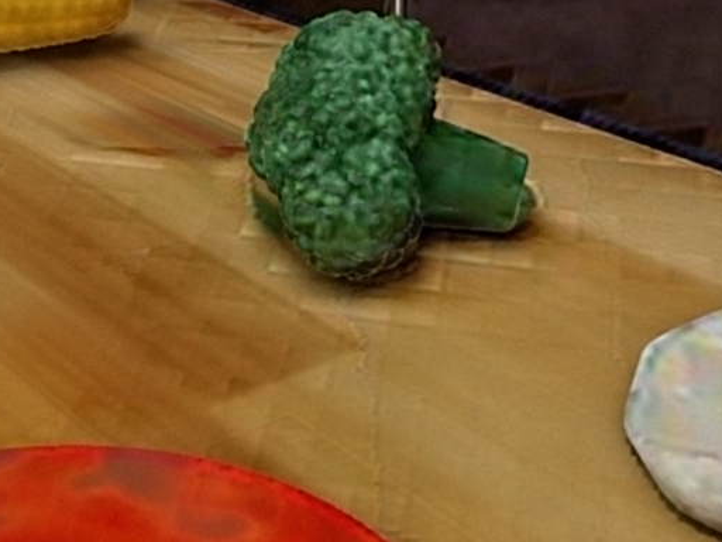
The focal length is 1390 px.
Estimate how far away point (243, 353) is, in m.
0.216
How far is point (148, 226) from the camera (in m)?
0.262
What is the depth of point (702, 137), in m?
0.288
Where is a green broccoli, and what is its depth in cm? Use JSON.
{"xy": [346, 95], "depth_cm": 23.2}
